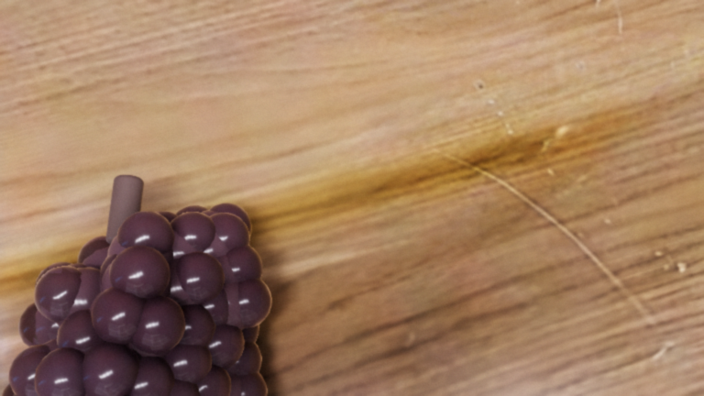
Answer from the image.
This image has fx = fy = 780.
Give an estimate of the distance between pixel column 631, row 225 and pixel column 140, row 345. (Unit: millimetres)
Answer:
Straight line: 199 mm.
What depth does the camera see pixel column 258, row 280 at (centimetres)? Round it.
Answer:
Approximately 29 cm.
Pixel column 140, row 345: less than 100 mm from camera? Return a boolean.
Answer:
false
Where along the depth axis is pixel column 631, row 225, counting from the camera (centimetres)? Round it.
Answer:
32 cm, roughly.
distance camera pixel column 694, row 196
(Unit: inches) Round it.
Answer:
About 13 in from the camera.
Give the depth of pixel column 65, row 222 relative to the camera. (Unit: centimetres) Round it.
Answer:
Approximately 32 cm.
